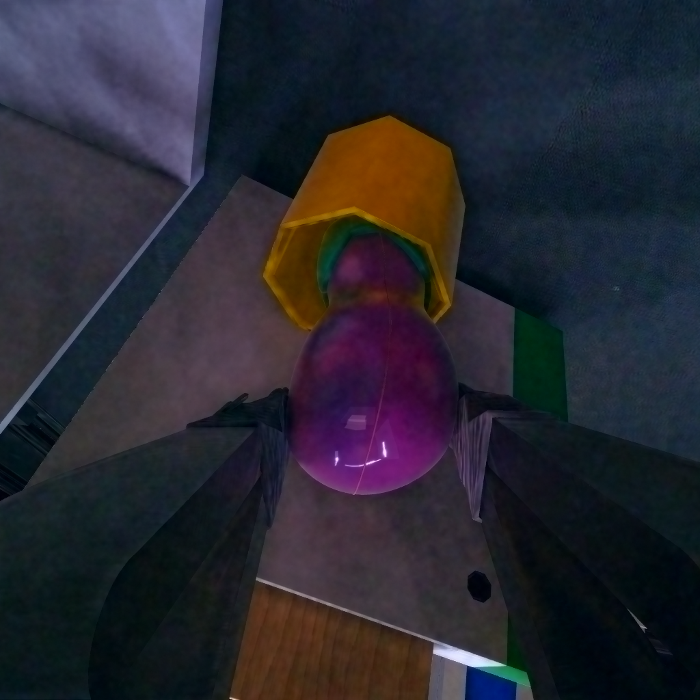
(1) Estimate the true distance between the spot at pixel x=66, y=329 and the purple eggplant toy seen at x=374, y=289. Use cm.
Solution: 9.1 cm
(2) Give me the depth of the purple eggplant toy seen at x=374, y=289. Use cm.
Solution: 10.9 cm
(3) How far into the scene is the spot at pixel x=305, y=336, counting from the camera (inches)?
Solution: 5.9 in
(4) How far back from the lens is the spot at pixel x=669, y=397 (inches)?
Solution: 9.2 in
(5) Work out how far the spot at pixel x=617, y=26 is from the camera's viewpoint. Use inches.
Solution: 5.1 in
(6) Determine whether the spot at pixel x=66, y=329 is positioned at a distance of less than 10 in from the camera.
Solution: yes
